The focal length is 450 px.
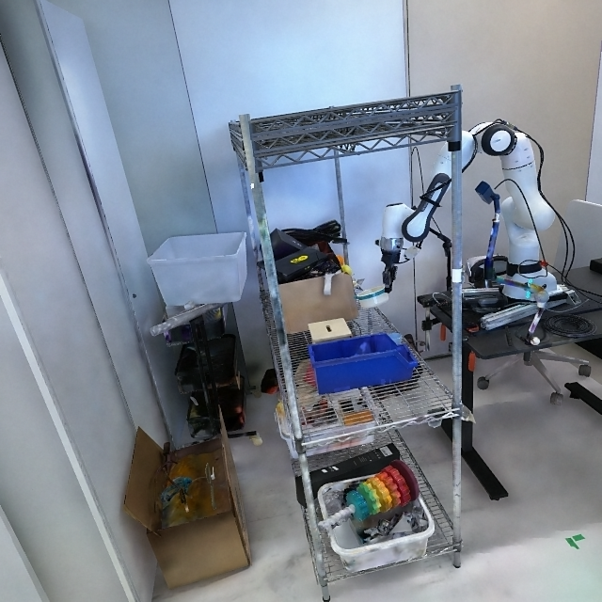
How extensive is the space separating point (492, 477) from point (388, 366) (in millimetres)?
845

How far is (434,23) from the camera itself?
2.307 meters

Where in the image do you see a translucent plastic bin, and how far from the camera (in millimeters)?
(182,269), 2117 millimeters

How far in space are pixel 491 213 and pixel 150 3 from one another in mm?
2129

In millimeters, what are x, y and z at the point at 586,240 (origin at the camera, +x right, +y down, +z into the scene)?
(1538, -327, 2442)

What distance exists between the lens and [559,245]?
2657mm

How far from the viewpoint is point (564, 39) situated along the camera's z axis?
244.1cm

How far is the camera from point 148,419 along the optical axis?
6.890ft

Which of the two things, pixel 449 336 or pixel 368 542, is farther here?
pixel 449 336

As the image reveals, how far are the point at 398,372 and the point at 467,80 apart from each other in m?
1.770

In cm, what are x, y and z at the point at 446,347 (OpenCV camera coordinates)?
(97.2, 31.1, 303.0)

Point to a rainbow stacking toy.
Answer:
[383, 493]

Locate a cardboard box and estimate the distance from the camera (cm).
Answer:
(171,532), 164.9 cm

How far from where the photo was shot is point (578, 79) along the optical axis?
2.530 meters

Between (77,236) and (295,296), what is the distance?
0.904 meters

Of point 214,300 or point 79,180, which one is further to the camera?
point 214,300

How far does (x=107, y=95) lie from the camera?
7.167ft

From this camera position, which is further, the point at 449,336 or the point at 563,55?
the point at 449,336

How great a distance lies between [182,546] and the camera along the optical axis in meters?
1.685

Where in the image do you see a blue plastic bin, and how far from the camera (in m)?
(373, 357), 1.506 m

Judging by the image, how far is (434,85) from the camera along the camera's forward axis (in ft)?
7.920
